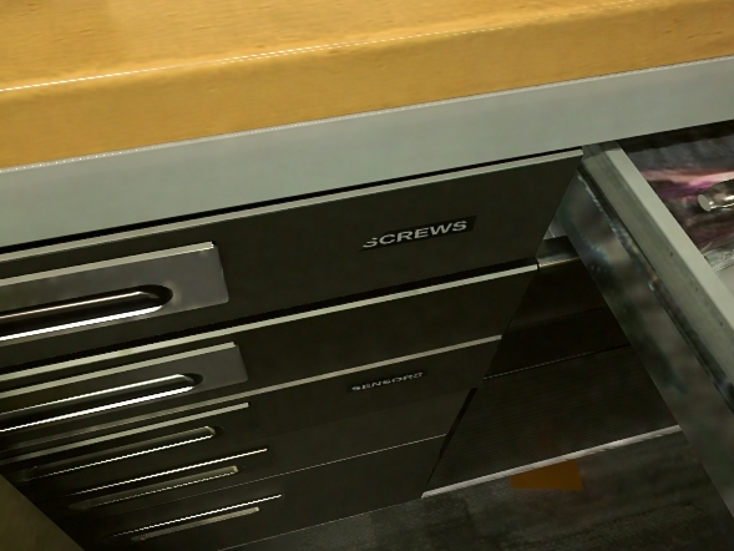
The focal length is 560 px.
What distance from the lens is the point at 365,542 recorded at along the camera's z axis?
3.157 ft

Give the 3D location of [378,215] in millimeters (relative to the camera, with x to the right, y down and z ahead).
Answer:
(5, -30, 270)

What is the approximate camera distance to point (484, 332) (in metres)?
0.402

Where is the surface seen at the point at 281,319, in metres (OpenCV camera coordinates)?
(-0.049, 0.025, 0.315)

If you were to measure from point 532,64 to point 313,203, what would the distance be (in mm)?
107

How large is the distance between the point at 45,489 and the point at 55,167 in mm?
326

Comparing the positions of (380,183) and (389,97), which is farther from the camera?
(380,183)

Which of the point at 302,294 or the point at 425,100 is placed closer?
the point at 425,100

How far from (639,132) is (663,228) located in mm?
48

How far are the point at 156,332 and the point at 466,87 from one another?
8.00 inches

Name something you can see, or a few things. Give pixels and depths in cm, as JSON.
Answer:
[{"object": "drawer", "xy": [121, 439], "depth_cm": 37.6}]

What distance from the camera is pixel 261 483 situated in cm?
58.6

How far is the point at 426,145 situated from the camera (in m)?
0.241

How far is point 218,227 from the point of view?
24.6 cm

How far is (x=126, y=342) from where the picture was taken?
11.91 inches

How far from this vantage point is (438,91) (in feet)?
0.722

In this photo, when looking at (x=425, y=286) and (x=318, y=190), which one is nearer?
(x=318, y=190)

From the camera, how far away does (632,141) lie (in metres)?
0.345
